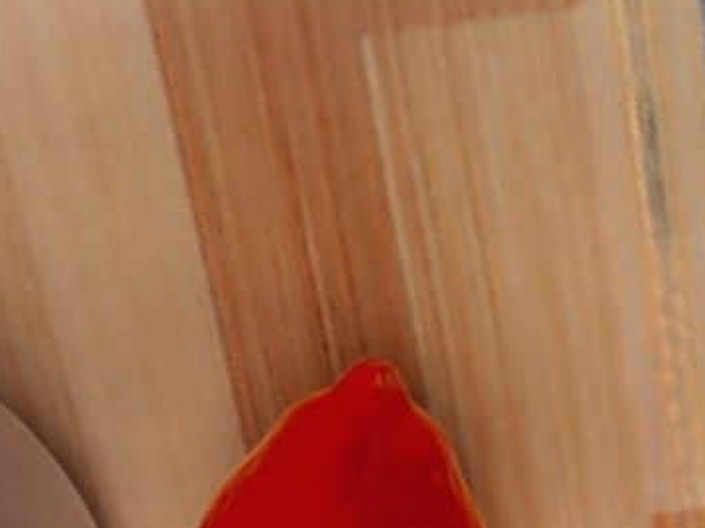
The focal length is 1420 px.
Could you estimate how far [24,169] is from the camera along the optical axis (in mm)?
210

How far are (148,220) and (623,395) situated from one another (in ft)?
0.234

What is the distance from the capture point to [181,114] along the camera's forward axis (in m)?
0.197

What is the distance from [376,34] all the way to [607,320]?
1.86 inches

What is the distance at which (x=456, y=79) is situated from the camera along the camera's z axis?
18.0cm

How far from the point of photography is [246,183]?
19.7 cm

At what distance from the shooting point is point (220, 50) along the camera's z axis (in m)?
0.191

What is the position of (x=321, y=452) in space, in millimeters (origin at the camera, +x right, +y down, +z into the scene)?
(-4, 23, 175)

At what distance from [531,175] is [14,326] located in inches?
3.43

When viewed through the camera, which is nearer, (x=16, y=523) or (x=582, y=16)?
(x=582, y=16)

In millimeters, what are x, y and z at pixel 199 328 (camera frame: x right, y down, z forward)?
(-22, 9, 208)

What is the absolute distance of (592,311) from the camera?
0.603ft

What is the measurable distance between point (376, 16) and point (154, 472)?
8.2 cm

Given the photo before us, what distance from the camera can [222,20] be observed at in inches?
7.46

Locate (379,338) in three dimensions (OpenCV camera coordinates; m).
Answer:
(0.004, 0.010, 0.197)

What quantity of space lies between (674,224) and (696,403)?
2.4cm

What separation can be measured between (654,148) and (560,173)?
12 mm

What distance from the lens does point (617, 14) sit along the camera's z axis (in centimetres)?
17.0

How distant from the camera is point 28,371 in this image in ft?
0.730

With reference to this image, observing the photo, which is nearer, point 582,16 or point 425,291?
point 582,16
